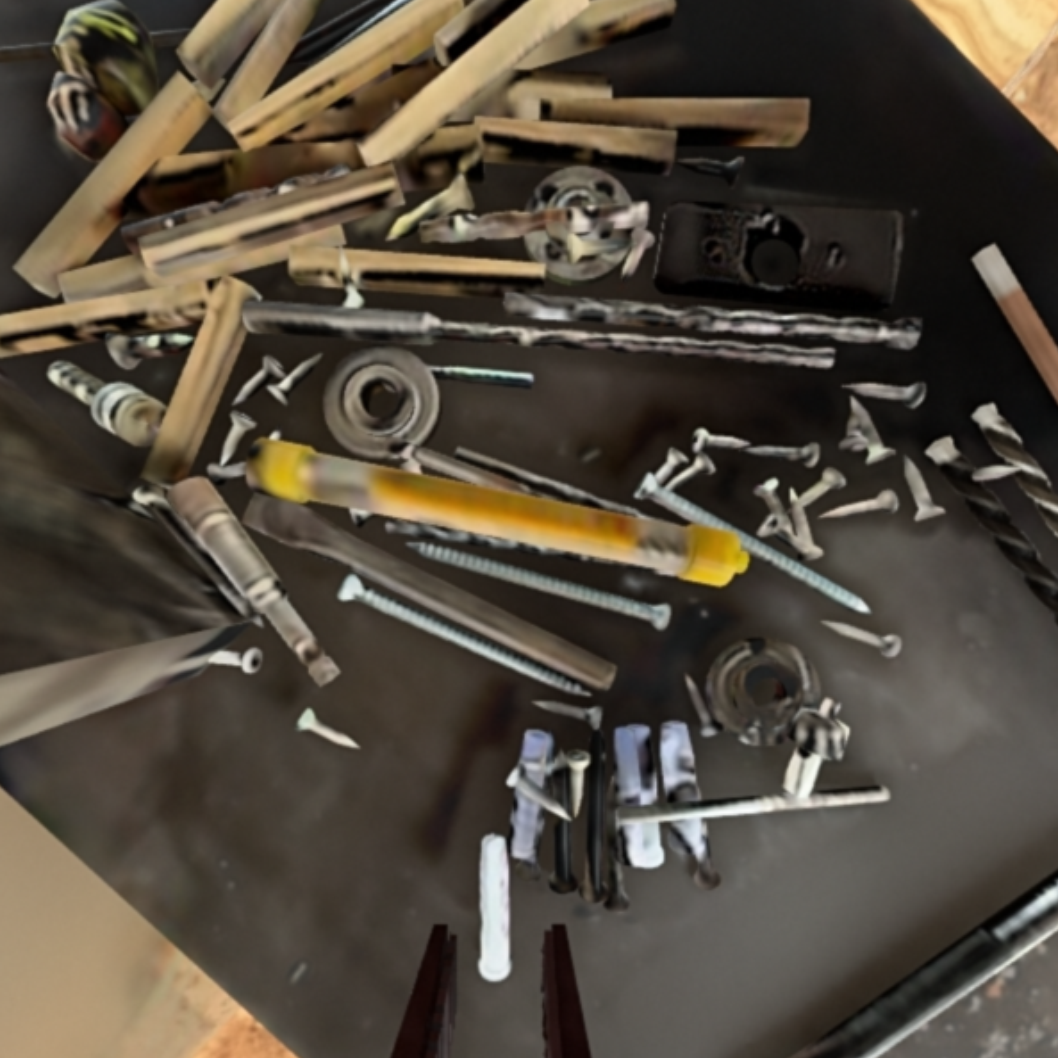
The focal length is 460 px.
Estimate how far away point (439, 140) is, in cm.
12.4
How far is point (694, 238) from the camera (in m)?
0.130
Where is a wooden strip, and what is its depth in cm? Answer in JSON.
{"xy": [548, 145], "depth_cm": 12.6}
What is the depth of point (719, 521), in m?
0.129
